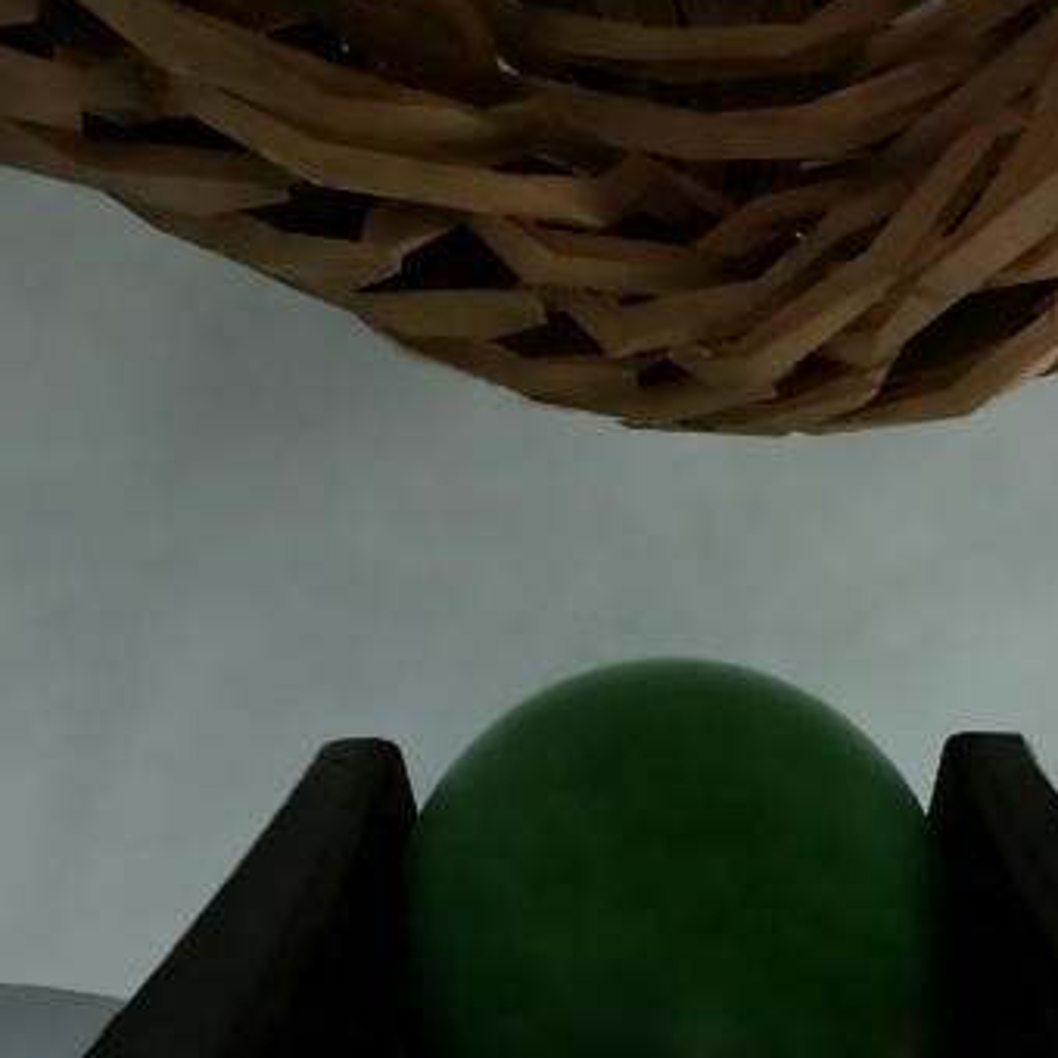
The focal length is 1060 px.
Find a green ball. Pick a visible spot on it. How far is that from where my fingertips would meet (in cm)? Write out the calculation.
Where the fingertips would meet: pixel (671, 830), depth ≈ 9.4 cm
Green ball: pixel (630, 916), depth ≈ 6.4 cm
Forward = object depth - fingertip depth = 6.4 - 9.4 = -3.0 cm
Right of the fingertips ≈ -0.3 cm
Down from the fingertips ≈ 0.0 cm
Straight-line distance = sqrt(forward^2 + right^2 + down^2) = sqrt((-3.0)^2 + (-0.3)^2 + 0.0^2) = 3.0 cm
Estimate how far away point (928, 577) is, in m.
0.17
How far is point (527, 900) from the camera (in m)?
0.07
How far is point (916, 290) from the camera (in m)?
0.06
